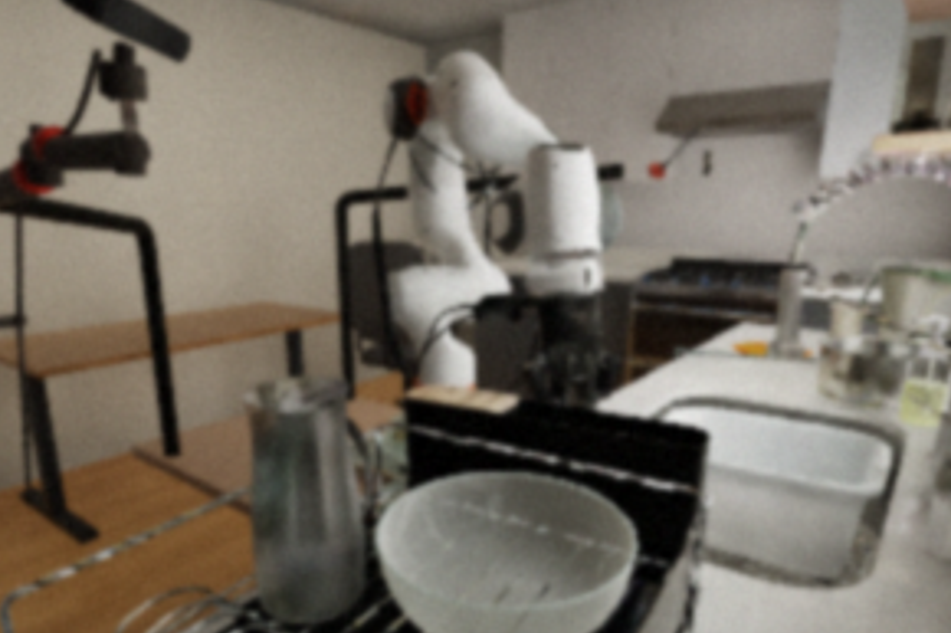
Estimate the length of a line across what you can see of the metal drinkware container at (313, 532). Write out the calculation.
Real span ≈ 17.7 cm
Edge pixels: (304, 377), (319, 619)
Span in the image = sqrt((319 - 304)^2 + (619 - 377)^2) = 242 px
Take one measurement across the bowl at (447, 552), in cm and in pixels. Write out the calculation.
Real span ≈ 18.2 cm
Edge pixels: (380, 565), (632, 565)
Span in the image = 632 - 380 = 252 px
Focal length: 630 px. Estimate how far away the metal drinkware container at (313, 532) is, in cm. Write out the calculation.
Depth = focal length * real span / span in the image = 630 * 17.7 / 242 = 46.1 cm
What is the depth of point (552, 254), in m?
0.73
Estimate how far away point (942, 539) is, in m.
0.70
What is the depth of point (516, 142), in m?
0.93
